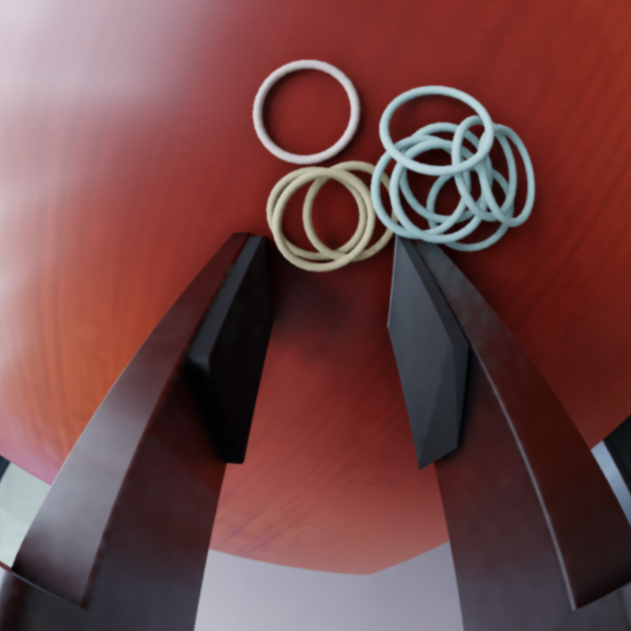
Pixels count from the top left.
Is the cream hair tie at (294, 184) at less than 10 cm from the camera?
Yes
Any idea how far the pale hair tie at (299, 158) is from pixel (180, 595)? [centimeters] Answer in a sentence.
The actual distance between the pale hair tie at (299, 158) and pixel (180, 595) is close to 7.1 cm.
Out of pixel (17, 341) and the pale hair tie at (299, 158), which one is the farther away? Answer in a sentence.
Of pixel (17, 341) and the pale hair tie at (299, 158), the one with the larger depth is pixel (17, 341).
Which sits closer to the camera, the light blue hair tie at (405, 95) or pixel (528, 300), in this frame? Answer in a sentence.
In the comparison between the light blue hair tie at (405, 95) and pixel (528, 300), the closer to the camera is the light blue hair tie at (405, 95).
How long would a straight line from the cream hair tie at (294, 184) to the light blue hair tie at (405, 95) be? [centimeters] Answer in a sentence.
From the cream hair tie at (294, 184) to the light blue hair tie at (405, 95) it is 2.7 cm.
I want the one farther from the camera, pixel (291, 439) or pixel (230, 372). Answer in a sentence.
Of pixel (291, 439) and pixel (230, 372), the more distant from the viewpoint is pixel (291, 439).
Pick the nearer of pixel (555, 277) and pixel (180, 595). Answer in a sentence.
Measured from the camera, the closer of pixel (555, 277) and pixel (180, 595) is pixel (180, 595).
